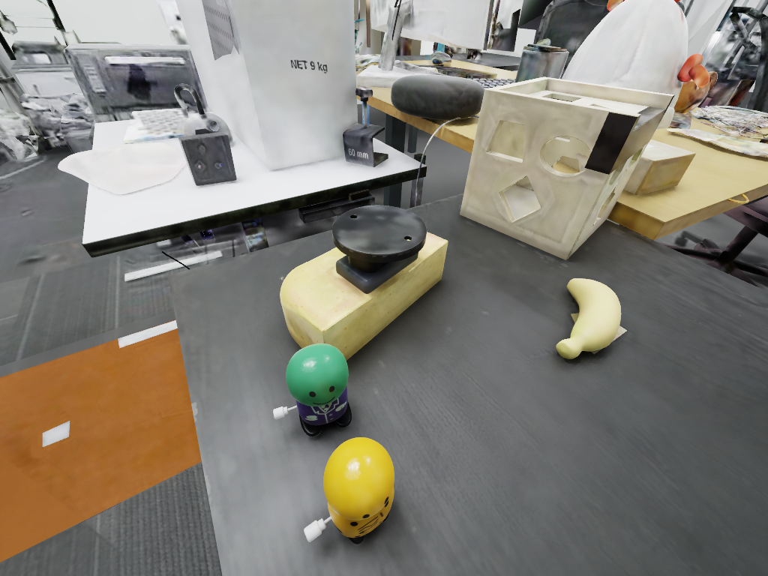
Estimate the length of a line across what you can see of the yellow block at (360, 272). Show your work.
Physical span ~ 12.8 cm
Edges: (290, 333), (422, 220)
Span in pixels = sqrt((422 - 290)**2 + (333 - 220)**2) = 174 px
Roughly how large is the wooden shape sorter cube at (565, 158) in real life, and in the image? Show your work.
Physical span ~ 20.8 cm
Edges: (547, 252), (581, 81)
Span in pixels = sqrt((581 - 547)**2 + (252 - 81)**2) = 174 px
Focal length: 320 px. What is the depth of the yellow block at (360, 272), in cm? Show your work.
Distance = focal length * physical span / span in pixels = 320 * 12.8 / 174 = 23.5 cm
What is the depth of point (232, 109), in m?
0.819
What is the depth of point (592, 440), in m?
0.198
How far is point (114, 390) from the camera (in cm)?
102.6
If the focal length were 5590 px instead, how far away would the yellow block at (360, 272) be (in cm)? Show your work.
Distance = focal length * physical span / span in pixels = 5590 * 12.8 / 174 = 411.2 cm
